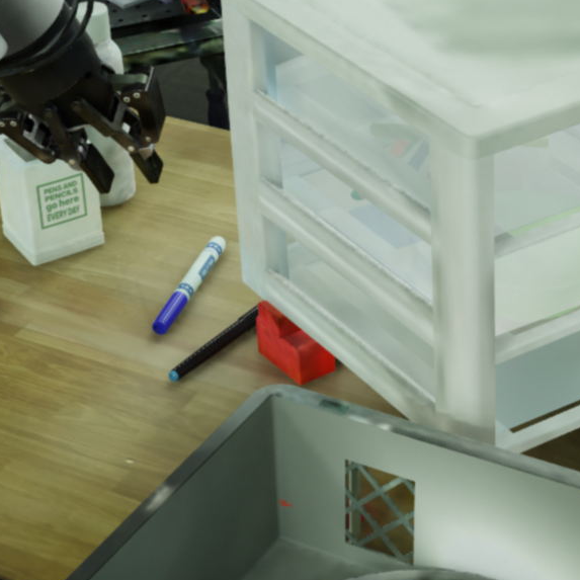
Need to know the nearer one: the surface at <215, 479> or the black marker at <219, 342>. Return JSON.
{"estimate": "surface at <215, 479>"}
Hey, which is nearer the camera, the surface at <110, 334> or the surface at <458, 56>? Return JSON.
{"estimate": "surface at <458, 56>"}
distance from camera to the surface at <178, 301>, in feet? Return JSON.
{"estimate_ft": 5.3}
I need the actual distance from the surface at <110, 334> to the black marker at <219, 342>, not the on-screen one. Give it in feet. Return JSON.
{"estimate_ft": 0.3}
what depth is the surface at <474, 178> at
Give it in feet. Return JSON.
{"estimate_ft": 4.0}
How far away does the surface at <339, 524> sit from the point where this was shot, in feet? Return JSON.
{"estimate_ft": 4.4}
I'd like the distance from the camera to the surface at <527, 560>. Give it in feet. Return JSON.
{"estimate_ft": 4.2}
